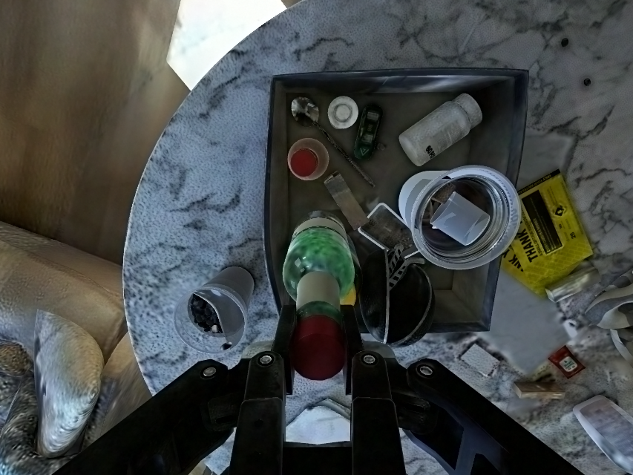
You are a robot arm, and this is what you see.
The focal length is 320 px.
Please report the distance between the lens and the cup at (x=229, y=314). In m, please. 0.402 m
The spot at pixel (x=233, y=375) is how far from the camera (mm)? 112 mm
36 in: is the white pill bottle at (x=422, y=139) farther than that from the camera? no
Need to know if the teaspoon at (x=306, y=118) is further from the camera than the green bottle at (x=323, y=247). yes
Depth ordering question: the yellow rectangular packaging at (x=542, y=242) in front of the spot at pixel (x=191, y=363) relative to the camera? yes
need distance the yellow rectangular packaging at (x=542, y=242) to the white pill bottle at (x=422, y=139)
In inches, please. 10.5 in
